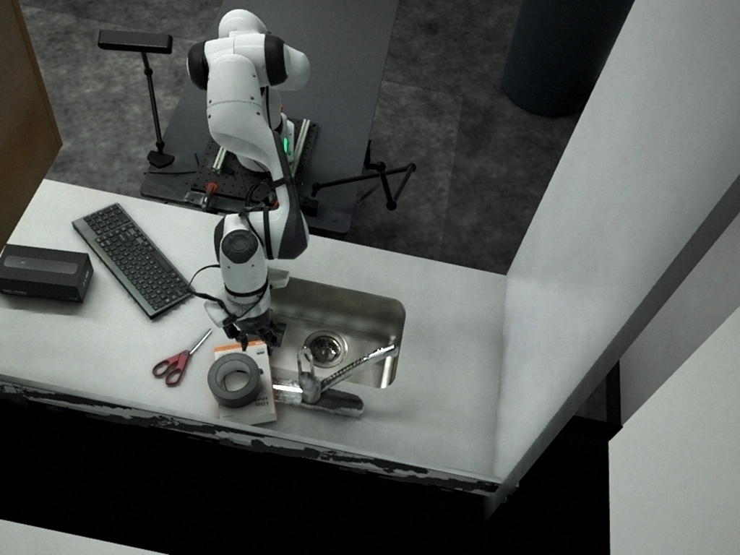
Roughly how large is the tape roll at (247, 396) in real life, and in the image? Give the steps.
Physical span ≈ 12.7 cm
Edges: (222, 355), (247, 405)
Span in pixels = √((247 - 222)² + (405 - 355)²) = 56 px
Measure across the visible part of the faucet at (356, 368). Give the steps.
Physical span ≈ 25.1 cm
Edges: (303, 398), (397, 346)
Span in pixels = √((397 - 303)² + (398 - 346)²) = 107 px
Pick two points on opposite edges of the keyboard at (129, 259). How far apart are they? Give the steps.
Physical span ≈ 14.0 cm
Edges: (112, 274), (152, 241)
Span in pixels = √((152 - 112)² + (274 - 241)²) = 52 px
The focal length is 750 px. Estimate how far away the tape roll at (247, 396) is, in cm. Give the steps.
Depth = focal length · physical span / span in pixels = 750 · 12.7 / 56 = 170.1 cm
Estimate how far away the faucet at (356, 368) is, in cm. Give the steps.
Depth = focal length · physical span / span in pixels = 750 · 25.1 / 107 = 175.9 cm
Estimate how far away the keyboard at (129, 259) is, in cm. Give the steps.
Depth = focal length · physical span / span in pixels = 750 · 14.0 / 52 = 201.9 cm
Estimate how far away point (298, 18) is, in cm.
264.6
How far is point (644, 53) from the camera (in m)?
1.232
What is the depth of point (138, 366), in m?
1.781
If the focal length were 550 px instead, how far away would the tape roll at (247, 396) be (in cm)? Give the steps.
Depth = focal length · physical span / span in pixels = 550 · 12.7 / 56 = 124.7 cm
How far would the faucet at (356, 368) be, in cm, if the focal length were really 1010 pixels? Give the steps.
Depth = focal length · physical span / span in pixels = 1010 · 25.1 / 107 = 236.9 cm
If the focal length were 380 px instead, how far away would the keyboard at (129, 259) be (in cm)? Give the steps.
Depth = focal length · physical span / span in pixels = 380 · 14.0 / 52 = 102.3 cm
